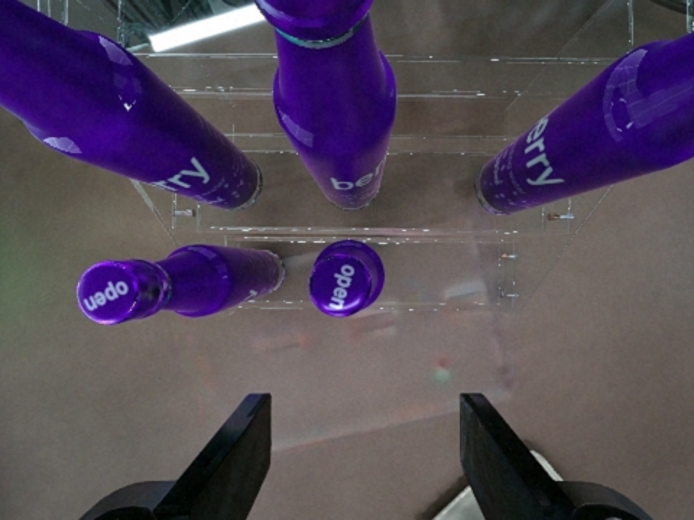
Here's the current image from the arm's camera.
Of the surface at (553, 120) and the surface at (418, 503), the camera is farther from the surface at (418, 503).
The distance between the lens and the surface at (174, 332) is 0.324 m.
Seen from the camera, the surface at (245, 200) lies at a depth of 0.219 m.
